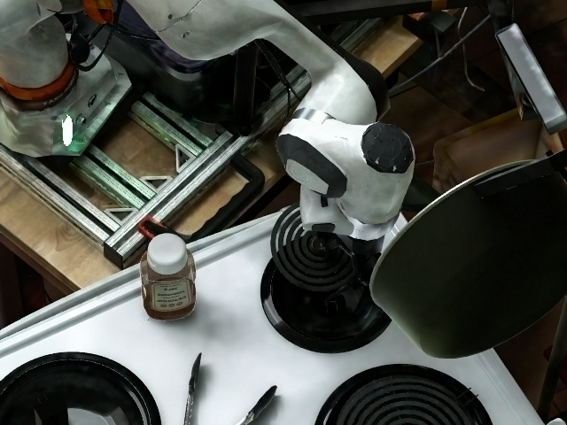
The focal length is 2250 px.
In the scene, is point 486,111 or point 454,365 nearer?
point 454,365

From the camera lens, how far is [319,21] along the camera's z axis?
3238 millimetres

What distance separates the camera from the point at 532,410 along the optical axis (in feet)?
10.008

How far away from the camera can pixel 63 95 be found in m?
3.307

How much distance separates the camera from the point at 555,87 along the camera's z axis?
4.412 meters

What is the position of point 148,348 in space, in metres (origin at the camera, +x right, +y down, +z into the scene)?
(-0.186, 0.187, 3.099)

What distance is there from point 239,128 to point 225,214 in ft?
0.467

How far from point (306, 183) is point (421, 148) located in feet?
4.778

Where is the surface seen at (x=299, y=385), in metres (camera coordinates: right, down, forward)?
(0.022, 0.236, 3.073)

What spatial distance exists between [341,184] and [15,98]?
25.01 inches

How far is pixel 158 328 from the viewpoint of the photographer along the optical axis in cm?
311.5

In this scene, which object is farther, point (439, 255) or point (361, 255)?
point (361, 255)

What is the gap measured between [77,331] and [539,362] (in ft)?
3.370

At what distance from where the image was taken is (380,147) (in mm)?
2826

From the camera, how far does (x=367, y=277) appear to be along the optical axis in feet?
10.109

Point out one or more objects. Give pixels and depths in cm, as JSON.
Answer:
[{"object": "ketchup bottle", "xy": [166, 288], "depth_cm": 305.3}]

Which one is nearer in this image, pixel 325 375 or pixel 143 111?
pixel 325 375

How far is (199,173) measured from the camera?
3403 mm
